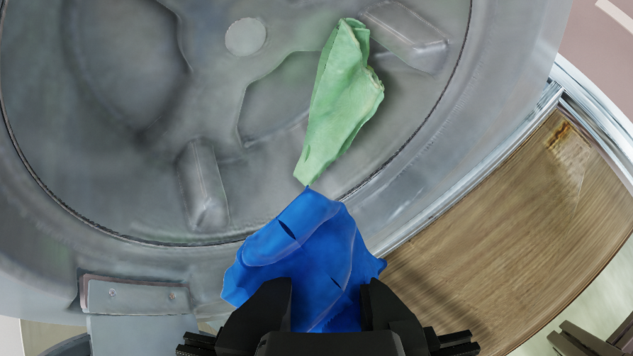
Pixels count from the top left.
Q: distance from camera to the green cloth at (355, 103)? Use a full sentence.
A: From the look of it, the green cloth at (355, 103) is 0.179 m from the camera.
Q: How long do you think the green cloth at (355, 103) is? Use a full sentence.
A: The longest side of the green cloth at (355, 103) is approximately 0.096 m.
